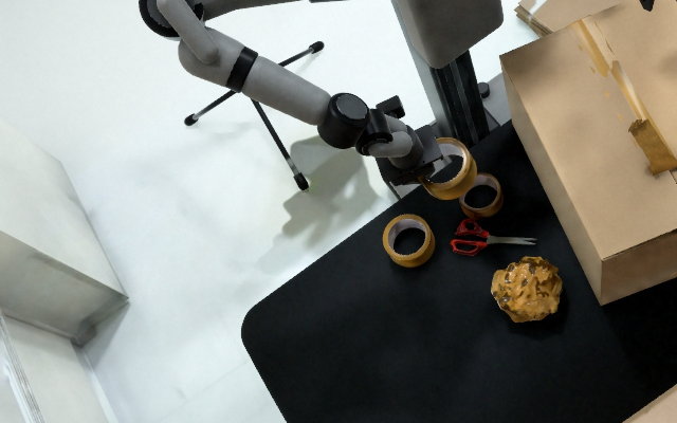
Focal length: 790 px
What depth does the camera see the brown packing tape roll located at column 482, row 215 at? Roughly is fine. -> 1.5 m
Please estimate how far the brown tape strip located at column 662, row 151 lies from the red-handled scissors located at column 507, row 239. Roughly is fine. -> 0.4 m
At what distance from the camera does the brown tape strip located at column 662, row 151 appear? Roughly is fine. -> 1.2 m
